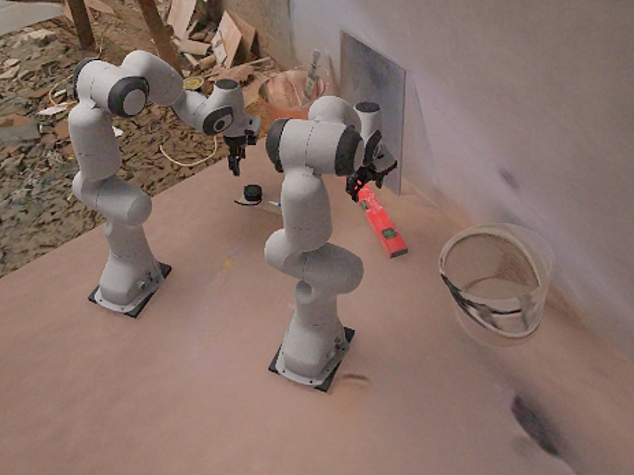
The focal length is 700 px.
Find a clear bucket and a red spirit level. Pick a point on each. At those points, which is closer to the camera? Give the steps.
Clear bucket: at (505, 260), depth ≈ 200.4 cm
Red spirit level: at (371, 211), depth ≈ 226.0 cm
Compare the depths: 200.4 < 226.0
Answer: clear bucket
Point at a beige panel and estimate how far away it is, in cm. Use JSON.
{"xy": [185, 0], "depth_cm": 305.3}
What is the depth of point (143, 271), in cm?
206.2
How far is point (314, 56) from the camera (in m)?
2.425
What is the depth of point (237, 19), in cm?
293.1
